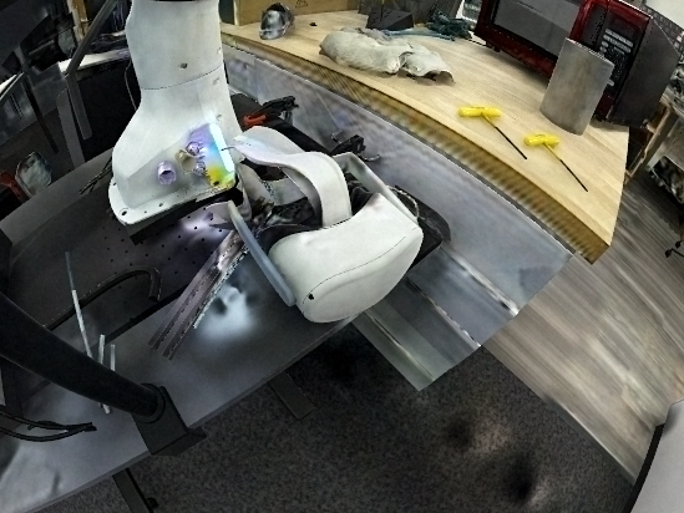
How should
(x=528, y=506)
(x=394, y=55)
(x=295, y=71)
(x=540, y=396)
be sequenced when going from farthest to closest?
(x=540, y=396), (x=528, y=506), (x=295, y=71), (x=394, y=55)

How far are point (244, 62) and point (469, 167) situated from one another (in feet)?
2.211

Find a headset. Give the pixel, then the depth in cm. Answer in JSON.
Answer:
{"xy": [295, 265], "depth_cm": 26.9}

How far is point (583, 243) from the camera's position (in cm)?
28.6

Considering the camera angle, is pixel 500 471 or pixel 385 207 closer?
pixel 385 207

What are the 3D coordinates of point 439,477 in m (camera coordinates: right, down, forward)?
(0.317, 0.724, 0.789)

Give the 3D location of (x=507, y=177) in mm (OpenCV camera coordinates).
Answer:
(205, -95, 332)

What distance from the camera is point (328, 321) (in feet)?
1.005

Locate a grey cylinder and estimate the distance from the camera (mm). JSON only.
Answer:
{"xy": [577, 76], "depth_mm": 335}

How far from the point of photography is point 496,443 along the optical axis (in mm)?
847

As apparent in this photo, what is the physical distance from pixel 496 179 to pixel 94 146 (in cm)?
163.0

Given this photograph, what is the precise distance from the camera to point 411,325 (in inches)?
27.71

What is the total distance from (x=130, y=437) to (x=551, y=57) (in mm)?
986

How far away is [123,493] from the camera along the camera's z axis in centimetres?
57.8

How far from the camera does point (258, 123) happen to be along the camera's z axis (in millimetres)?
527

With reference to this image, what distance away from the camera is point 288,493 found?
74.8cm

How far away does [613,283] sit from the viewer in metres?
1.267

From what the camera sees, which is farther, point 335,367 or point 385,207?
point 335,367

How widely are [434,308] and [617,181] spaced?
0.421 meters
